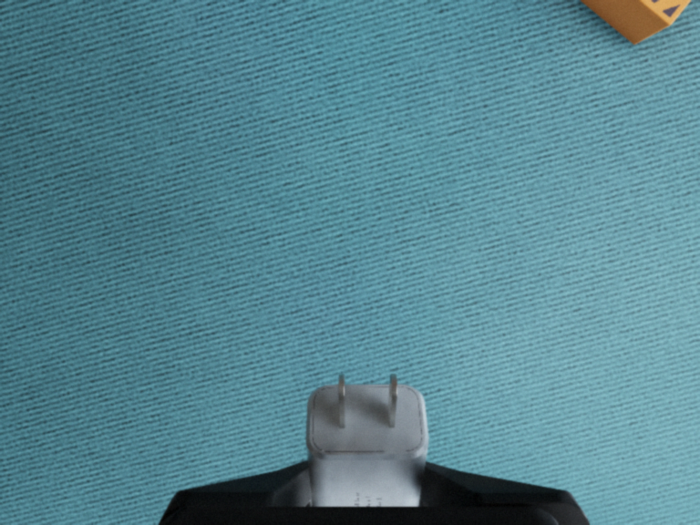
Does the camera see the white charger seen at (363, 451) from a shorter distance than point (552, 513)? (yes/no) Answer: No.
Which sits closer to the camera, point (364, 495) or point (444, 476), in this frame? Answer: Point (444, 476).
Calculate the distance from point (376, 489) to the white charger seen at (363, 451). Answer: Approximately 1.7 cm.
